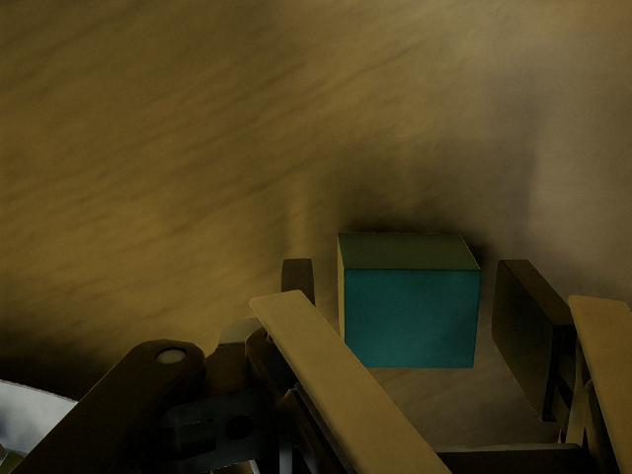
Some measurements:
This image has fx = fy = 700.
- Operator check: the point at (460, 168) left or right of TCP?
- right
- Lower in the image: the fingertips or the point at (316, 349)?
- the point at (316, 349)
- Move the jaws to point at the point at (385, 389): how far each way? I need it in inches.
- left: 0.0in / down: 1.4in
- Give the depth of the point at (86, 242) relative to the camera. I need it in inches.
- 7.1in
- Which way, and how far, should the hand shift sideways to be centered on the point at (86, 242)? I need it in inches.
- left: 3.2in
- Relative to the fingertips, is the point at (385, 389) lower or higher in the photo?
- lower
